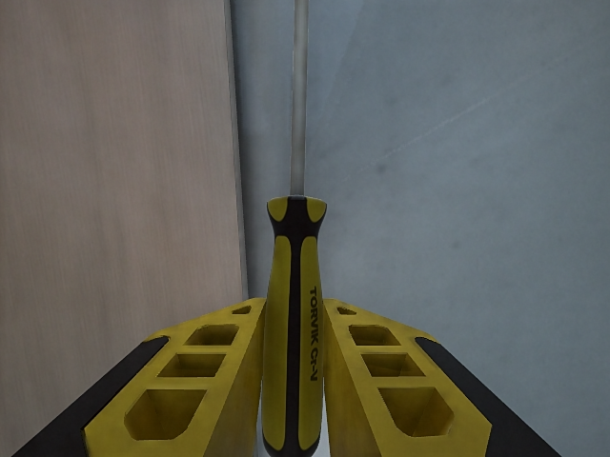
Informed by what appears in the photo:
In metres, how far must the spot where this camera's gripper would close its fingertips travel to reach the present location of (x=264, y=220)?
0.06

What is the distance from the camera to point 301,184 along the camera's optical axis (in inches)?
3.44

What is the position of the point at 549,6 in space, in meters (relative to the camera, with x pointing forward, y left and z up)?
(0.143, -0.137, 0.125)

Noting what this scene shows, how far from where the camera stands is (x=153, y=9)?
0.11m

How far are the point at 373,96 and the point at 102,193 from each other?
14.1 centimetres

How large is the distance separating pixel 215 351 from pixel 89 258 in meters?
0.10

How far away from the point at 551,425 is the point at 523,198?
0.460ft

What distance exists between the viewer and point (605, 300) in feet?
0.51

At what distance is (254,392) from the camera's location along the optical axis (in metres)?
0.07

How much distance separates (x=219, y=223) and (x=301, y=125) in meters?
0.06

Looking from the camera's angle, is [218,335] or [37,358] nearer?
[218,335]

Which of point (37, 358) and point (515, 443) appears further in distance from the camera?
point (37, 358)

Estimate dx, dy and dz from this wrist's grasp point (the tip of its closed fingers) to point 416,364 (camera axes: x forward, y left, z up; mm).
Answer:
(-40, -28, 1)

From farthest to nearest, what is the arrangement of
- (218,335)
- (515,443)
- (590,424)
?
(590,424)
(218,335)
(515,443)

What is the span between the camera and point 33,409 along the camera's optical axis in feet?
0.38

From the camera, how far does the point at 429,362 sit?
0.06m

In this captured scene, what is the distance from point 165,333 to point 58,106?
117 mm

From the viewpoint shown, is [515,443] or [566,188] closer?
[515,443]

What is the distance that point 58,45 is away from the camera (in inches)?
4.33

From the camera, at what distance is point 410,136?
0.14m

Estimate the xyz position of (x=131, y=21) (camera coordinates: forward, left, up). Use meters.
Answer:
(0.112, 0.076, 0.091)

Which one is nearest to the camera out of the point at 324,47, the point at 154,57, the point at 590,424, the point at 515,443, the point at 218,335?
the point at 515,443

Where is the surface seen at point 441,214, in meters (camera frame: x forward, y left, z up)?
(0.144, -0.077, 0.008)

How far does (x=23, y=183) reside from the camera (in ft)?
0.37

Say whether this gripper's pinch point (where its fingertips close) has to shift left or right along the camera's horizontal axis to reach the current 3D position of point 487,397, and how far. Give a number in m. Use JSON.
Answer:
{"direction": "right", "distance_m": 0.037}

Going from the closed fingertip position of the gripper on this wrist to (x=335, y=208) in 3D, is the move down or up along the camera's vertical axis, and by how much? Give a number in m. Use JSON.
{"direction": "up", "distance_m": 0.041}
